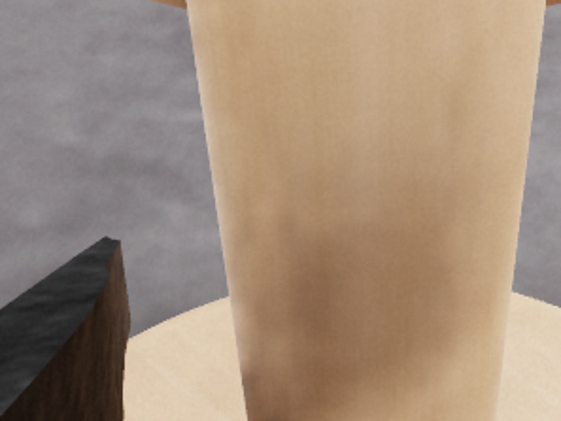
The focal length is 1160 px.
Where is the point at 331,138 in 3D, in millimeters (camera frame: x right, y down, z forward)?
(3, -5, 78)

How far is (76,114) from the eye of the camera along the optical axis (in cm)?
28.4

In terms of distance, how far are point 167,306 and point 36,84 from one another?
0.080m

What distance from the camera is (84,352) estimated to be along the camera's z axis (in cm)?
10.2

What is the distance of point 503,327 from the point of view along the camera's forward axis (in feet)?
0.323

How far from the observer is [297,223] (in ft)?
0.278

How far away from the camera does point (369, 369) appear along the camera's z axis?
0.098 metres

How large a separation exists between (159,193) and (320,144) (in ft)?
0.616

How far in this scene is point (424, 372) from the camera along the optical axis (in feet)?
0.321

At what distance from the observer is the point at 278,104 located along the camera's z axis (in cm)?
7.6

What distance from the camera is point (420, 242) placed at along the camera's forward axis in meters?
0.086

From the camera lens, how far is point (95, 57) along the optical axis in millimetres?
298

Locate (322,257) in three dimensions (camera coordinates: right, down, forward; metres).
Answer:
(0.003, 0.003, 0.087)

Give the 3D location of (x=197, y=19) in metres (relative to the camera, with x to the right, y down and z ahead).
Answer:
(-0.005, -0.012, 0.075)
